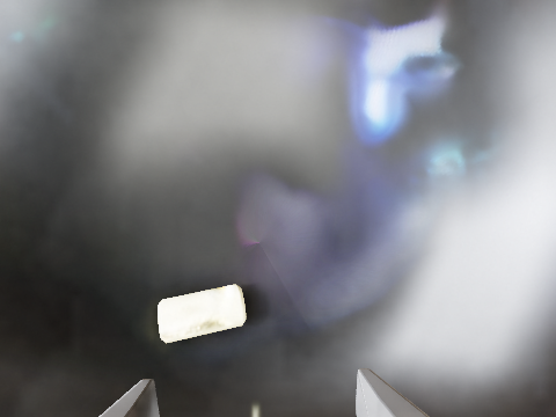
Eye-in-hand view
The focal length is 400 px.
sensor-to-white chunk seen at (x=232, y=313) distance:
7.5 in
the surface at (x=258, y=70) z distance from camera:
7.8 in
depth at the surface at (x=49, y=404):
6.7 in
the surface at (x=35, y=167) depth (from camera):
7.0 in
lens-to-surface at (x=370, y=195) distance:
8.3 in
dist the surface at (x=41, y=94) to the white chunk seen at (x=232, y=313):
5.1 in
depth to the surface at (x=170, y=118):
7.9 in
